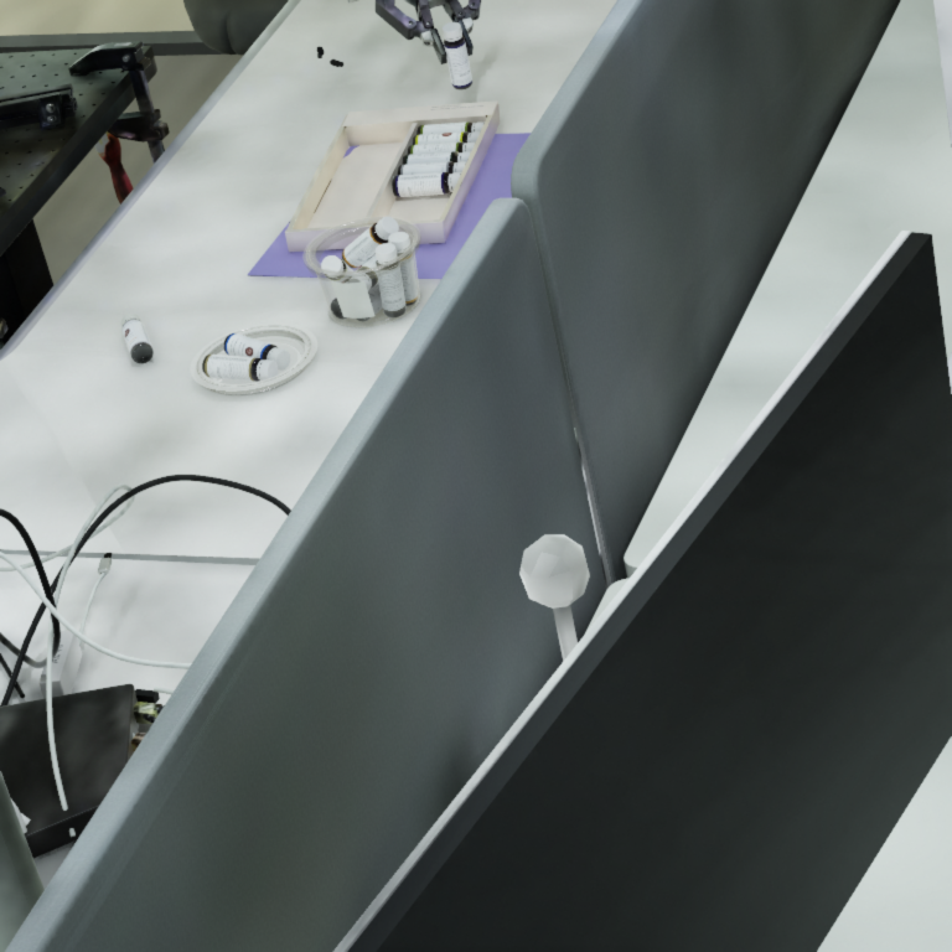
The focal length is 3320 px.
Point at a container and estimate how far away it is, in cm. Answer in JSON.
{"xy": [398, 275], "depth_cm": 341.7}
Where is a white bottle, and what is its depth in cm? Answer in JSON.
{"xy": [462, 70], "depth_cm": 380.5}
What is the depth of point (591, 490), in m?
2.94
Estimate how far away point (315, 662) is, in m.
2.38
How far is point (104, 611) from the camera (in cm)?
307.5
